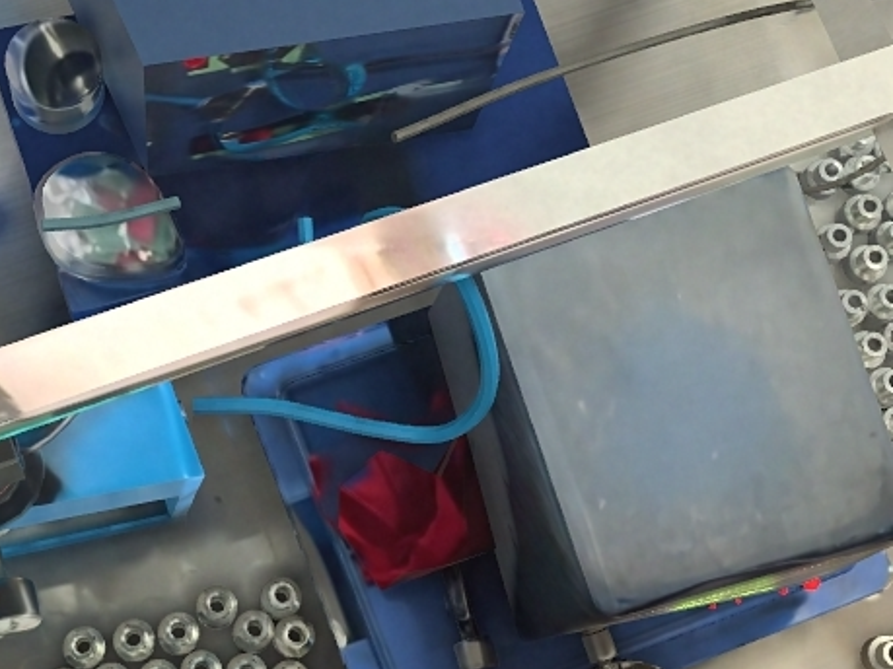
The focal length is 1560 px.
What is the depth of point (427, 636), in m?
1.04
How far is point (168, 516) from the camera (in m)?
1.11
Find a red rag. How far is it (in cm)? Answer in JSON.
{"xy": [392, 531], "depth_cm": 101.8}
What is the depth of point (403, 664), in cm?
103.5
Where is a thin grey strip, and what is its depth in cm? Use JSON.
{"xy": [734, 18], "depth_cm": 105.8}
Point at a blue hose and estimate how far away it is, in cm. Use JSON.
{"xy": [345, 422], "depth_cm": 95.5}
